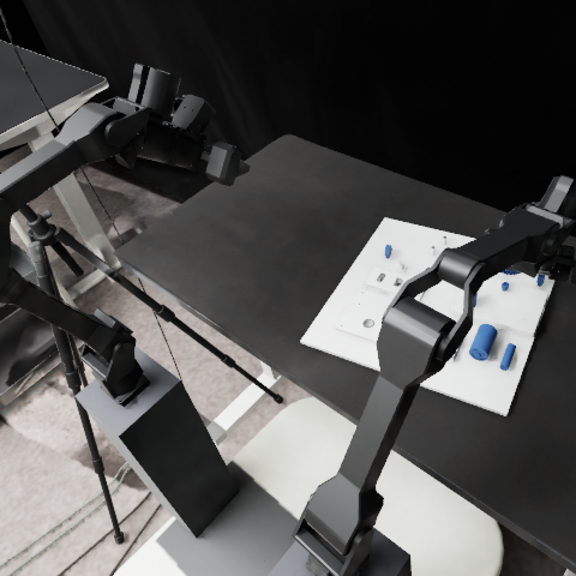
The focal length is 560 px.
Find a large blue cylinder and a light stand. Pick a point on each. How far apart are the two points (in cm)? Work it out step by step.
Large blue cylinder: pixel (485, 345), depth ≈ 94.5 cm
Light stand: pixel (42, 264), depth ≈ 123.1 cm
Offset across the image ≈ 90.5 cm
Depth offset = 123.1 − 94.5 = 28.6 cm
Distance = √(offset across the image² + depth offset²) = √(90.5² + 28.6²) = 94.9 cm
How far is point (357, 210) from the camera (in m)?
1.30
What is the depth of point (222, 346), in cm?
207.6
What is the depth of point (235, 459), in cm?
141.7
